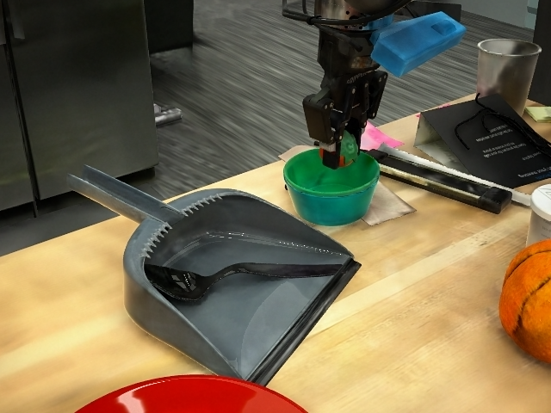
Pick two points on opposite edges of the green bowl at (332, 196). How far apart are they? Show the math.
Actual size ≈ 10.8 cm
Edge pixels: (285, 184), (374, 191)
Apparent size = √((374 - 285)² + (191 - 184)²) = 89 px
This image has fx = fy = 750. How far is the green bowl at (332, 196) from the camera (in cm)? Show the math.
Distance = focal length × actual size / apparent size = 750 × 10.8 / 89 = 91.0 cm
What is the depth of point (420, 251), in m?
0.868
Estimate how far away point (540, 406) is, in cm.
65.5
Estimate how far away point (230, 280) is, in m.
0.810
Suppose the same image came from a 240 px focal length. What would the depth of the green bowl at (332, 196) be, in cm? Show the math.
Distance = focal length × actual size / apparent size = 240 × 10.8 / 89 = 29.1 cm
